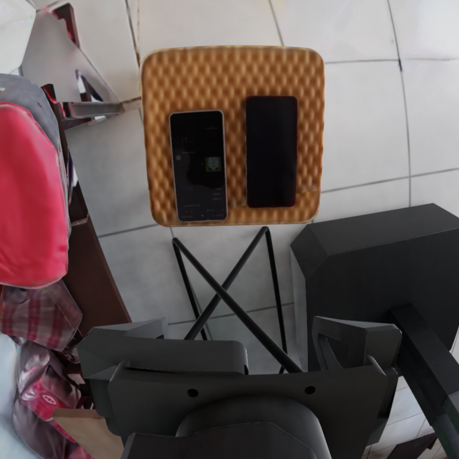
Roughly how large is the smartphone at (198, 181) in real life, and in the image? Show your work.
Physical size ≈ 16.7 cm
Endpoints: (195, 110), (201, 221)
Apparent size = √((201 - 195)² + (221 - 110)²) = 111 px
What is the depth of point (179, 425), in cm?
9.7
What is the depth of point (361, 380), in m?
0.094
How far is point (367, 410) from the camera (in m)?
0.097
